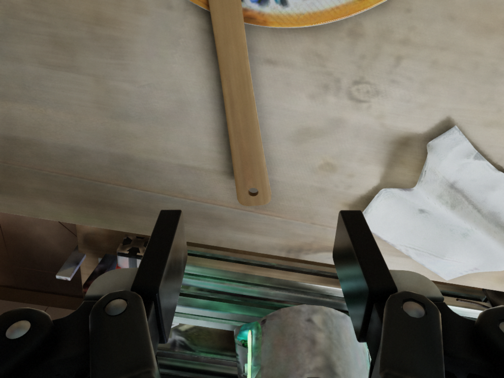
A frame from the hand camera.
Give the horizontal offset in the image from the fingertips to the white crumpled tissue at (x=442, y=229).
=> 17.2cm to the right
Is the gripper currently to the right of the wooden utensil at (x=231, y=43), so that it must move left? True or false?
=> true
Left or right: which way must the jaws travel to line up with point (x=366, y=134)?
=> right
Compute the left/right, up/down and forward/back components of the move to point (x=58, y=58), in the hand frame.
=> 15.5cm to the left, 1.9cm up and 19.4cm forward
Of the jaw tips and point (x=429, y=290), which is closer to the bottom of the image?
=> point (x=429, y=290)
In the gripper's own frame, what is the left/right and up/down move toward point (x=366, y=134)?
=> 9.3cm to the right and 4.0cm down
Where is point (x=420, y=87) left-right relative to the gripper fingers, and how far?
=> 12.7cm to the right
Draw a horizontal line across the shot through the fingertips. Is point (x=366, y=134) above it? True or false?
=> true
